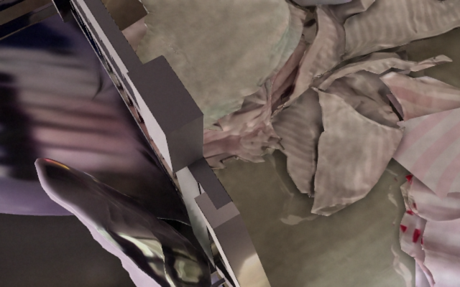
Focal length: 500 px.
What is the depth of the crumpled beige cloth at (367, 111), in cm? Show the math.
Actual size ≈ 12.5 cm
Opposite edges: (343, 66), (392, 156)
Size in pixels = √((392 − 343)² + (156 − 66)²) = 102 px
Distance = focal length × actual size ÷ size in pixels = 500 × 12.5 ÷ 102 = 61.3 cm
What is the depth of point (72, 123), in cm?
43.1
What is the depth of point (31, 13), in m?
0.480
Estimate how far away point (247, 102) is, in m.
0.551
